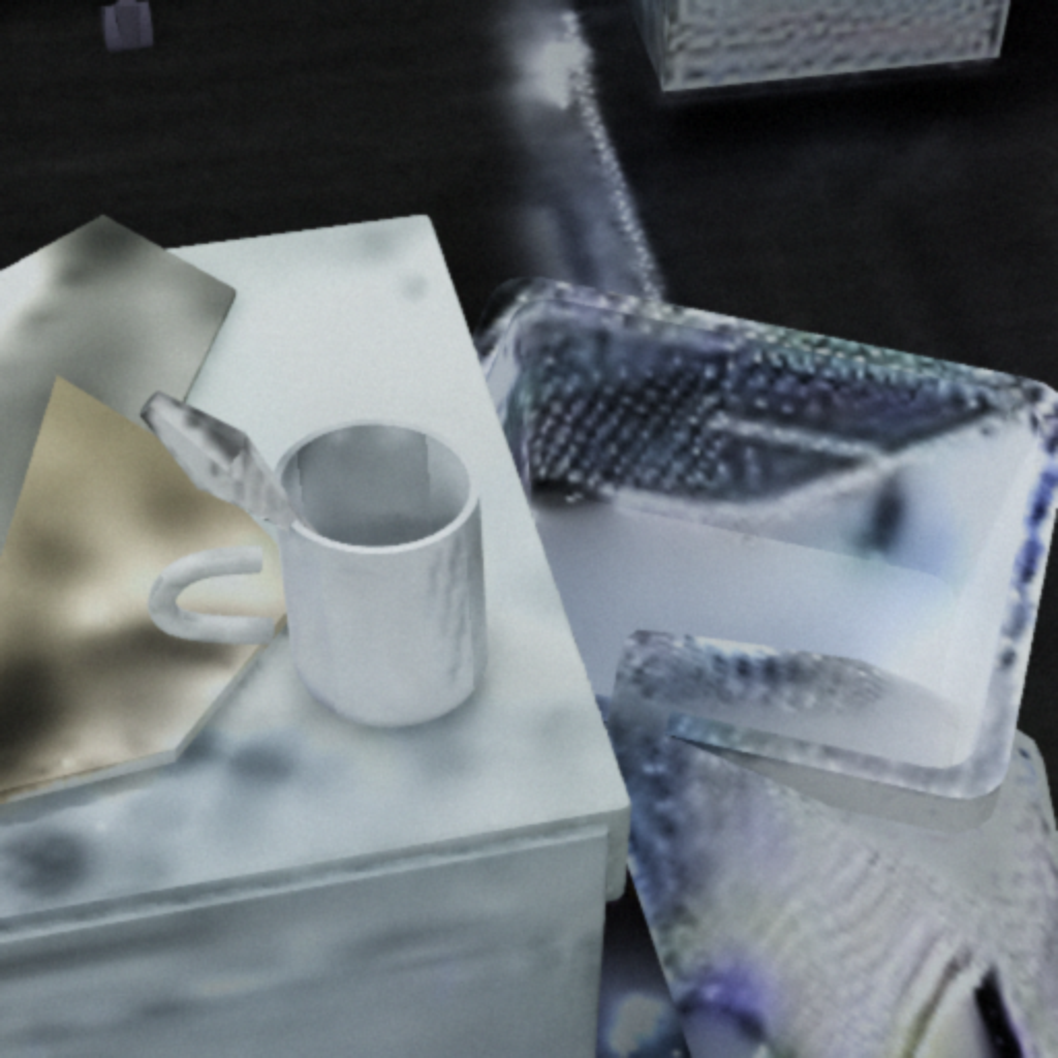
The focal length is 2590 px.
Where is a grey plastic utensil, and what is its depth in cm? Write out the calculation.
Location: (197, 437)
Opposite edges: (219, 497), (248, 438)
Size in the image = √((248 - 219)² + (497 - 438)²) = 66 px
Real size ≈ 2.1 cm
Depth = focal length × real size / size in the image = 2590 × 2.1 / 66 = 82.4 cm
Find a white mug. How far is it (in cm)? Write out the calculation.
Location: (372, 575)
Opposite edges: (372, 419), (389, 726)
Size in the image = √((389 - 372)² + (726 - 419)²) = 307 px
Real size ≈ 10.5 cm
Depth = focal length × real size / size in the image = 2590 × 10.5 / 307 = 88.6 cm
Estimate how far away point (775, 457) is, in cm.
166.2
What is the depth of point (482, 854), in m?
0.860
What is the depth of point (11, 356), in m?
1.023
